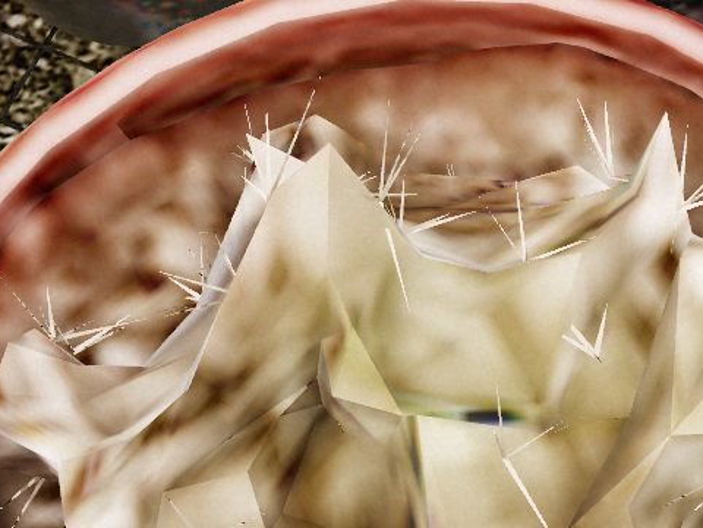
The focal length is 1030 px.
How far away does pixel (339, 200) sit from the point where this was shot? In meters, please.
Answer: 0.046m
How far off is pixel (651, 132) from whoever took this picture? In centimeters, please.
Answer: 7.0cm
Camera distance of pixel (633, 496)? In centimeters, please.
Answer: 4.5cm
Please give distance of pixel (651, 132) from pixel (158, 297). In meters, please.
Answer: 0.035m
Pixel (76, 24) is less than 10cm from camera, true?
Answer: No
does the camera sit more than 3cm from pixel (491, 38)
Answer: Yes
